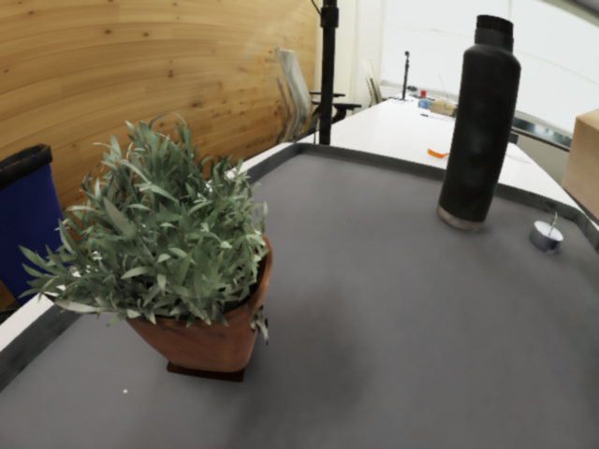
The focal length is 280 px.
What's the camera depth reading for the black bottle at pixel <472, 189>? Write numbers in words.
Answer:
two hundred eighty millimetres
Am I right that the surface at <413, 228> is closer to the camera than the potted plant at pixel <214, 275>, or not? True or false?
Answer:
false
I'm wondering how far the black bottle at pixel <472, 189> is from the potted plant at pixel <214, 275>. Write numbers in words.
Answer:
three hundred eight millimetres
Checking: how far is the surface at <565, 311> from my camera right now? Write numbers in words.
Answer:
one hundred eighty-four millimetres
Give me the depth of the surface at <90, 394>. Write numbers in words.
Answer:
one hundred twenty-four millimetres
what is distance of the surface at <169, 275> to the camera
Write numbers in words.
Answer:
eighty-two millimetres
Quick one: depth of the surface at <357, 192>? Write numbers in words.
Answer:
three hundred ninety-five millimetres
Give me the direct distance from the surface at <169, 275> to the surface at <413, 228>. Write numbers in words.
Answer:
two hundred ninety-three millimetres
